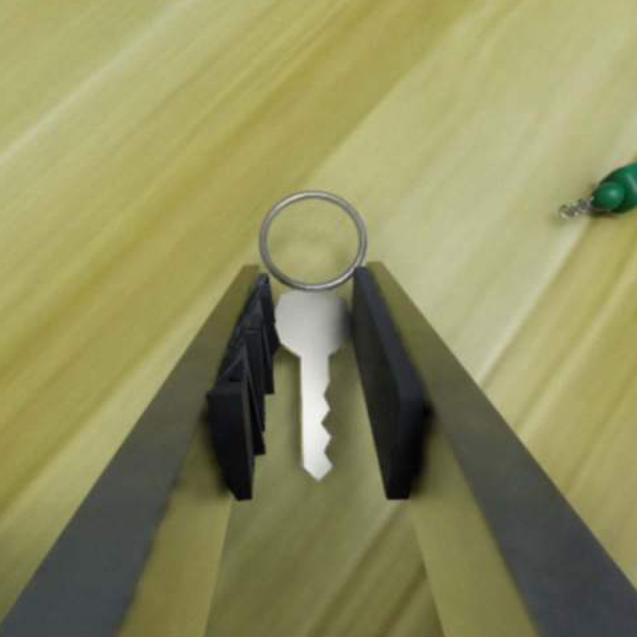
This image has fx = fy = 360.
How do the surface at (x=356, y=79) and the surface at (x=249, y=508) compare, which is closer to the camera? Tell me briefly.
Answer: The surface at (x=249, y=508) is nearer the lens.
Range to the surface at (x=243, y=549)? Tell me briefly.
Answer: I'd say 8.8 cm.
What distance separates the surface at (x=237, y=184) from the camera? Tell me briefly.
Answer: 11.6 cm from the camera.
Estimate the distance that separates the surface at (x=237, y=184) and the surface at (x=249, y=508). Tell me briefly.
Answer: Around 9.6 cm, point to point.
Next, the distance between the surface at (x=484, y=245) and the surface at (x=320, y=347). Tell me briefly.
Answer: About 6.5 cm, straight-line.
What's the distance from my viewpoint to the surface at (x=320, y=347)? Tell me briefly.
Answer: Somewhere near 8.3 cm.
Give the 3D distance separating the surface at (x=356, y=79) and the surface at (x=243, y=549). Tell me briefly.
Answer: I'd say 15.2 cm.
